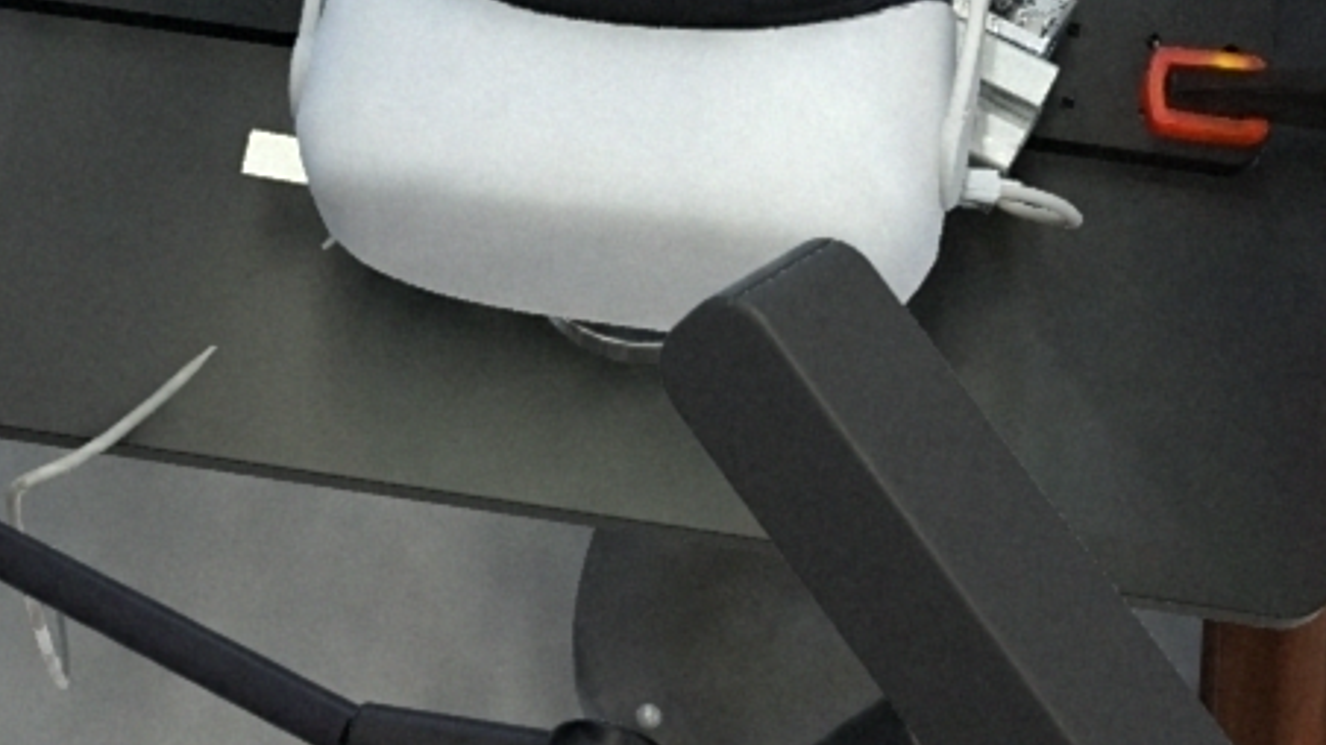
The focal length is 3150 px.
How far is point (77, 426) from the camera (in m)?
0.963
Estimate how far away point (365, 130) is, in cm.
85.0
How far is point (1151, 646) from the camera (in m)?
0.557
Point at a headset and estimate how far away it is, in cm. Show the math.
Location: (638, 118)
Edge pixels: (299, 37), (976, 111)
Span in pixels = √((976 - 299)² + (111 - 37)²) = 681 px
True span ≈ 18.8 cm
Distance = focal length × true span / span in pixels = 3150 × 18.8 / 681 = 87.0 cm
